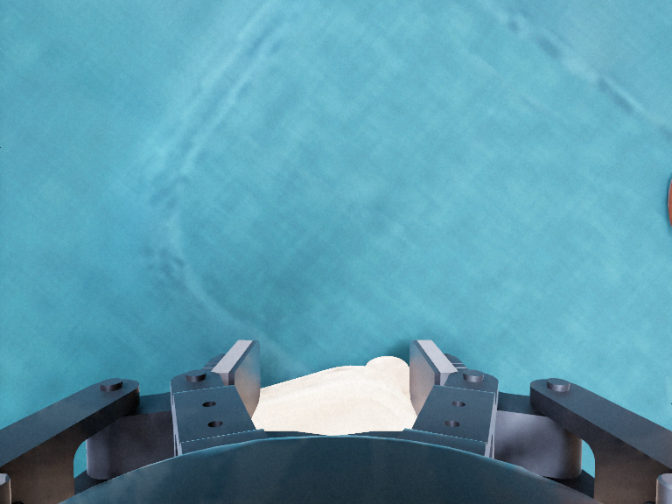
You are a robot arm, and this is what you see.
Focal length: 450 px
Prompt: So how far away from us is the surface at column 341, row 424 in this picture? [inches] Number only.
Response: 6.4

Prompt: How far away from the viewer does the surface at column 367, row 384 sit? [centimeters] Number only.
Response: 15.7

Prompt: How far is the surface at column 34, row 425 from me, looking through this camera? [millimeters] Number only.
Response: 87

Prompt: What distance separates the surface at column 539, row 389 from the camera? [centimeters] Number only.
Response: 10.6

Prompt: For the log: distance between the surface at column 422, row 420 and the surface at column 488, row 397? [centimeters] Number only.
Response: 1.8

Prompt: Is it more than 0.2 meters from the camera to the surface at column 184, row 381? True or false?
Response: False

